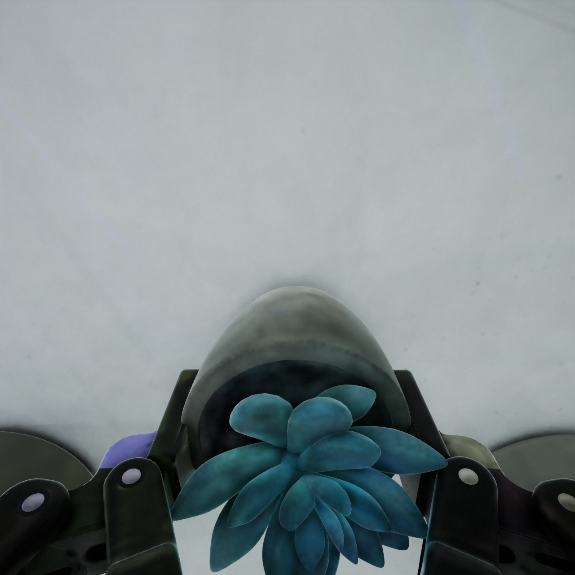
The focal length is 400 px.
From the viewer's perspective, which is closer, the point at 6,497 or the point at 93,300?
the point at 6,497

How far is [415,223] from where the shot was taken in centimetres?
15.2

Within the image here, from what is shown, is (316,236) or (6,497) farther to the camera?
(316,236)

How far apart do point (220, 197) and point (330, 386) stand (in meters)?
0.08

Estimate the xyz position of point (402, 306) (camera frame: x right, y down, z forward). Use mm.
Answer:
(48, 8, 167)

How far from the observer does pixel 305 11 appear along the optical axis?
12.4cm

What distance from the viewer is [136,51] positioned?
128mm

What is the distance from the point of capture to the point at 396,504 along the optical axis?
8.7cm

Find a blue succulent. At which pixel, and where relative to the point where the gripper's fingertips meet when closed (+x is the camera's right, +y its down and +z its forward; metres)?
[316,424], offset (0.003, -0.004, -0.054)

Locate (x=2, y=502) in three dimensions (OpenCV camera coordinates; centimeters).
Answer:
(-5.8, 4.4, 8.1)

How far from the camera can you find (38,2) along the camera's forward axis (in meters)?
0.12

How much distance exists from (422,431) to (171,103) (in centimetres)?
12.7

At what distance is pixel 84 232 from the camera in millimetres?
154

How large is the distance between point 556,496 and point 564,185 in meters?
0.11

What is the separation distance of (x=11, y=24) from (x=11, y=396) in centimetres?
15.3

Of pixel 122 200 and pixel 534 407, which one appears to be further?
pixel 534 407

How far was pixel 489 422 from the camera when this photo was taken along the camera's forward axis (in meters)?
0.19

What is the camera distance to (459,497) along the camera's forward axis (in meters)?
0.08
